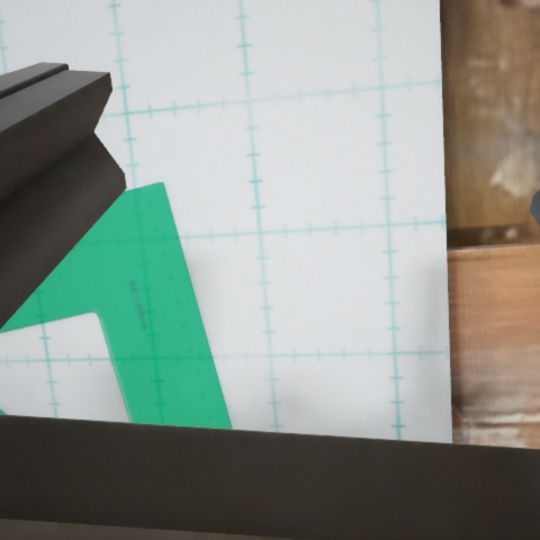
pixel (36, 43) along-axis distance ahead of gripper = 4.7 in
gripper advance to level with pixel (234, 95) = 4.0 in
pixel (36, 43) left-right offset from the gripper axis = 4.7 in left
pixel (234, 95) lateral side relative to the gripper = left
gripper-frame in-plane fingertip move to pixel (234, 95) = 1.5 in left, 0.7 in down
